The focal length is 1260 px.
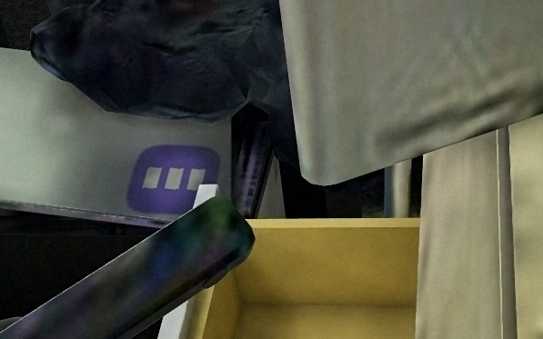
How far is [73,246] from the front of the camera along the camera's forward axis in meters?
1.29

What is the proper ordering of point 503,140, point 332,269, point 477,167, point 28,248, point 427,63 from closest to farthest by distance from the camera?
point 427,63, point 503,140, point 477,167, point 332,269, point 28,248

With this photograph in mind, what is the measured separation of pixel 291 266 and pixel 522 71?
0.64 metres

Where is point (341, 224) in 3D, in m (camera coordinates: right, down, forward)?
(0.064, 0.051, 1.156)

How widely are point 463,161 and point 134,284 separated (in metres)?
0.59

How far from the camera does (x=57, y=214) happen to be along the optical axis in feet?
3.97

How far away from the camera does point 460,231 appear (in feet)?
3.38

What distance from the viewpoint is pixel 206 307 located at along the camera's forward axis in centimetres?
108.8

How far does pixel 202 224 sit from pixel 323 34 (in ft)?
0.38

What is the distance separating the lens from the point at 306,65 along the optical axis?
0.53m

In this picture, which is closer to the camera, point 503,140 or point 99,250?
point 503,140

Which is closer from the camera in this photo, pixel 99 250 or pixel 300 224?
pixel 300 224

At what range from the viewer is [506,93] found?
0.58 meters

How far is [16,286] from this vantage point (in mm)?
1351

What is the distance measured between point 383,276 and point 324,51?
0.68 meters

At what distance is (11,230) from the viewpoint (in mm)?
1262

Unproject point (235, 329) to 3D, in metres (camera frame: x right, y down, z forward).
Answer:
(-0.035, 0.152, 1.196)

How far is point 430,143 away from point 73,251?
0.78m

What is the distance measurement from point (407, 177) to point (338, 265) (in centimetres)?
10.8

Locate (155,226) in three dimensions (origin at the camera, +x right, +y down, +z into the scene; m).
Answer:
(-0.111, 0.055, 1.208)

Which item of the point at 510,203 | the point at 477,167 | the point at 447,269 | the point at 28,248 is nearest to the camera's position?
the point at 510,203

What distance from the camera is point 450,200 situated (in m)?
1.06

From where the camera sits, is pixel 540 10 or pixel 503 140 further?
pixel 503 140
